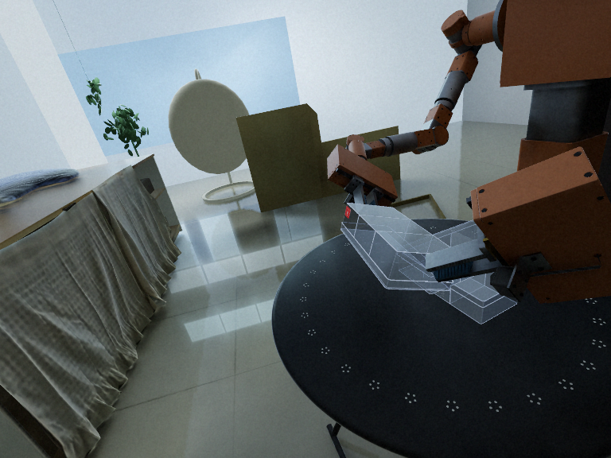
Q1. Is the distance from the camera to the point at [410, 363] greater than the distance to the point at [559, 249]? Yes or no?
A1. Yes

Q2. I need to know which of the clear plastic box at [403, 237] and the point at [574, 56] is farther from the camera.
A2. The point at [574, 56]

Q3. depth check: the point at [363, 353] vs the point at [451, 27], which is farther
A3. The point at [451, 27]

Q4. Looking at this photo, is the point at [544, 276] or the point at [541, 112] farther from where the picture was taken?
A4. The point at [541, 112]

